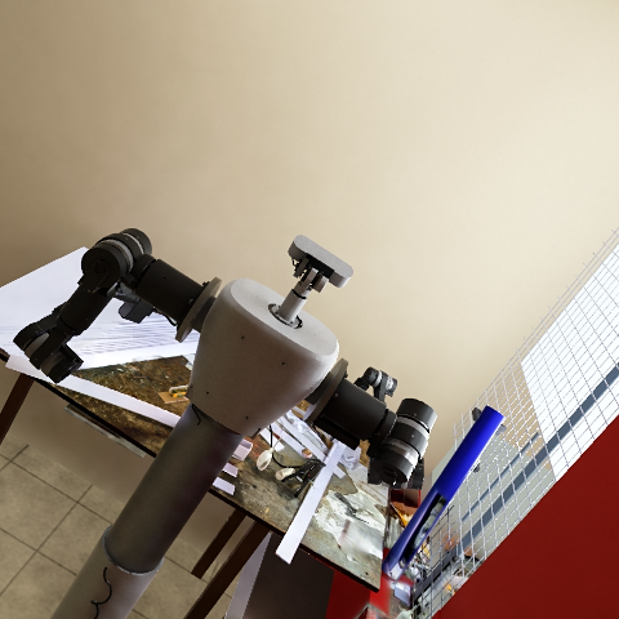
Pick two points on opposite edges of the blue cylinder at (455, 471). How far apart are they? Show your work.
Actual size ~ 62.0 cm
Edge pixels: (387, 574), (496, 410)
Size in the image = sqrt((496 - 387)**2 + (574 - 410)**2) = 197 px
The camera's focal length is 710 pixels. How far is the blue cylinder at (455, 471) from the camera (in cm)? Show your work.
Distance from the camera = focal length * actual size / size in the image = 710 * 62.0 / 197 = 223.5 cm
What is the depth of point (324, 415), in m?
1.672
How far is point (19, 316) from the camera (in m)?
2.156
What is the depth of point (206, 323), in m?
1.597
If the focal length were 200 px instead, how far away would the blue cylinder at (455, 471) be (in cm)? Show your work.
Distance from the camera = focal length * actual size / size in the image = 200 * 62.0 / 197 = 62.9 cm
